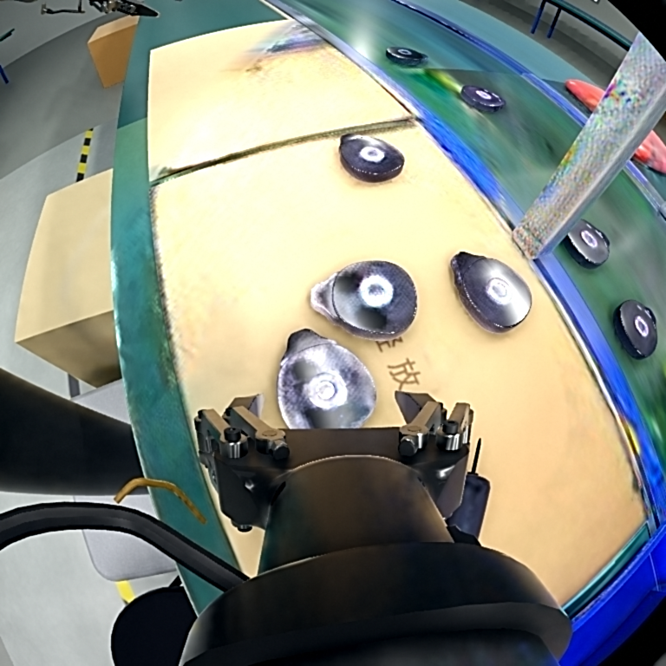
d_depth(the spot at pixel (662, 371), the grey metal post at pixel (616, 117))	0.123 m
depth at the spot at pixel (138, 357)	0.263 m
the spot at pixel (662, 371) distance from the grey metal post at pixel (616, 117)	0.303 m
